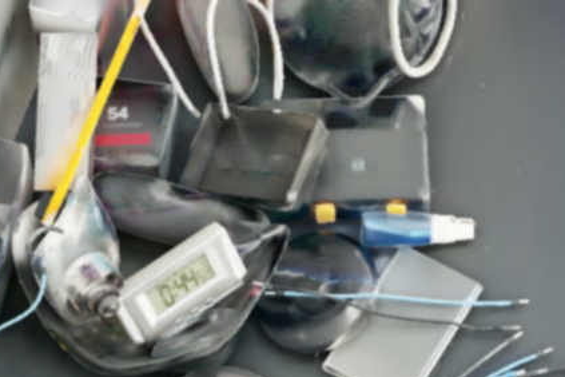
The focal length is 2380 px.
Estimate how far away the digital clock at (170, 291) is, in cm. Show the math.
True size ≈ 10.8 cm
Opposite edges: (121, 324), (234, 249)
Size in the image = √((234 − 121)² + (324 − 249)²) = 136 px
Distance = focal length × true size / size in the image = 2380 × 10.8 / 136 = 189.0 cm
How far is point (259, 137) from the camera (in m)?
1.98
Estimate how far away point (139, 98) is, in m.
1.98
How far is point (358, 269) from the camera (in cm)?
193.7
